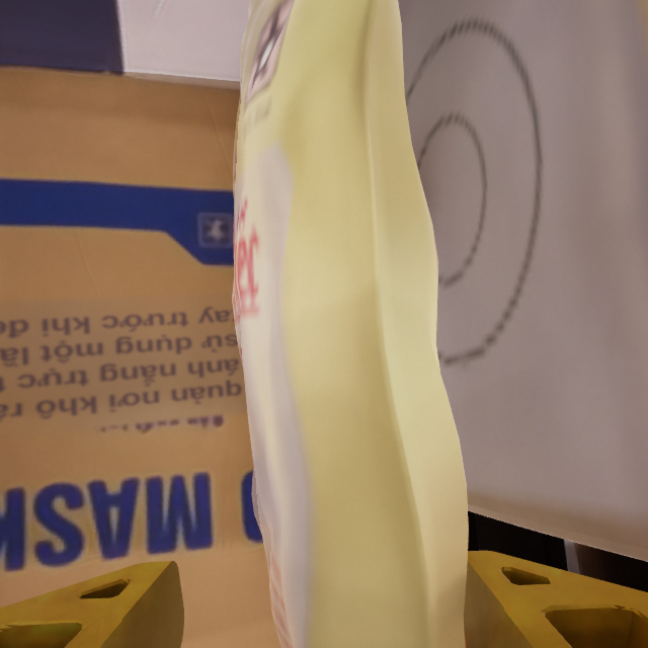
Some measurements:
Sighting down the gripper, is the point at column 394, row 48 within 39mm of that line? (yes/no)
no
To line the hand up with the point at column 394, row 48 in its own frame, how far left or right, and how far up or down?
11mm to the right and 80mm up
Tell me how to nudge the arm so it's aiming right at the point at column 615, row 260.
48mm to the right and 49mm up
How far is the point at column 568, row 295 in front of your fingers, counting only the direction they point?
approx. 24mm
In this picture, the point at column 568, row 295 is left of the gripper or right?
right
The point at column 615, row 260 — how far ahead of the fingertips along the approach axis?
approx. 15mm
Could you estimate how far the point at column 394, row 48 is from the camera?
approx. 77mm
